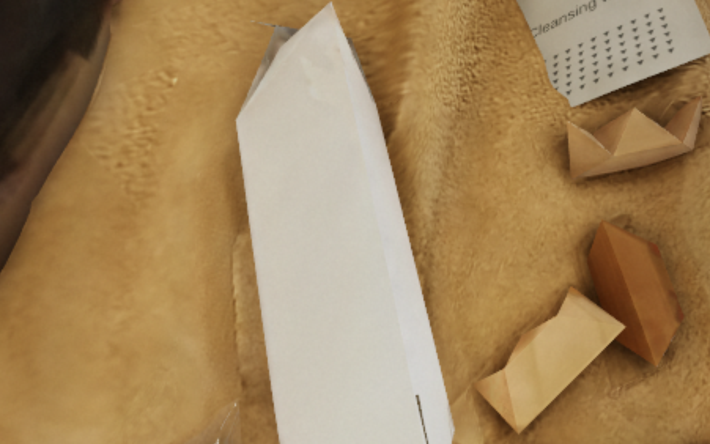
**Question:** Give me the range from the camera to the pale faceted block at <507, 389>.
1) 3 inches
2) 6 inches
3) 11 inches
4) 2 inches
**Answer:** 3

**Question:** Give me the range from the camera to the long white package at <312, 236>.
1) 22 inches
2) 10 inches
**Answer:** 2

**Question:** Give me the range from the camera to the spot at pixel <13, 384>.
1) 6 inches
2) 12 inches
**Answer:** 2

**Question:** Give me the range from the camera to the spot at pixel <479, 73>.
1) 13 inches
2) 8 inches
3) 20 inches
4) 5 inches
**Answer:** 1

**Question:** Give me the range from the camera to the spot at pixel <48, 292>.
1) 7 inches
2) 4 inches
3) 2 inches
4) 12 inches
**Answer:** 4

**Question:** Give me the range from the camera to the spot at pixel <652, 216>.
1) 24 inches
2) 12 inches
3) 6 inches
4) 3 inches
**Answer:** 2

**Question:** Camera distance of the spot at pixel <32, 202>?
1) 13 inches
2) 6 inches
**Answer:** 1

